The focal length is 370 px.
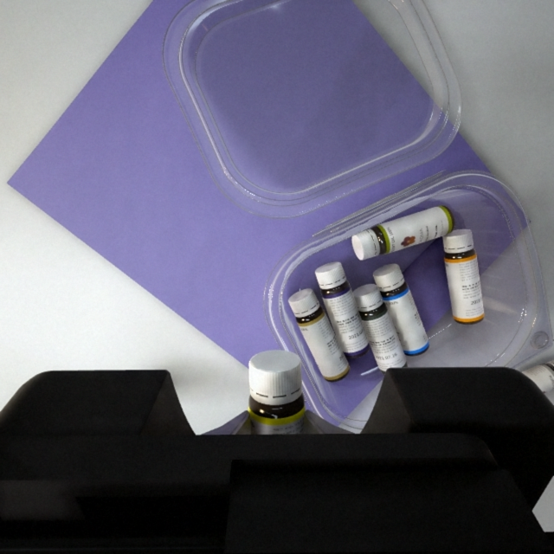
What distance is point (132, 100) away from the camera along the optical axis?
25.3 centimetres

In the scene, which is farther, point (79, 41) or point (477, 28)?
point (477, 28)

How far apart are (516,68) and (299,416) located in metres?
0.324

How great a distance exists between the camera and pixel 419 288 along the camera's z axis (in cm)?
31.9

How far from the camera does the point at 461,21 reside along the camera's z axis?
0.279 meters

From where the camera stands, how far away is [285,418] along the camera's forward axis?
14.2 centimetres

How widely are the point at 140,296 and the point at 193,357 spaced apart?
0.066 meters

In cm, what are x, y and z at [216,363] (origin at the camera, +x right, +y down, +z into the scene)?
(-5.1, 7.2, 30.7)

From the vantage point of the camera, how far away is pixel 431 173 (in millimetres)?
298

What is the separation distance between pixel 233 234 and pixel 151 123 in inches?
3.79

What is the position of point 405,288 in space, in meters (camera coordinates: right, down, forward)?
(0.102, 0.009, 0.290)

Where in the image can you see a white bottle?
[403, 304]

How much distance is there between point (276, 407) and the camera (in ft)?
0.467

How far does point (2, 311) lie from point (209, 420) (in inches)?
7.15

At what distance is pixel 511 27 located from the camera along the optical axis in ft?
0.937

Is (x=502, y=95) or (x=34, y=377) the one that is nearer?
(x=34, y=377)

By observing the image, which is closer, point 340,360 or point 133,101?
point 133,101

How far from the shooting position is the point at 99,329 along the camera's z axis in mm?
286
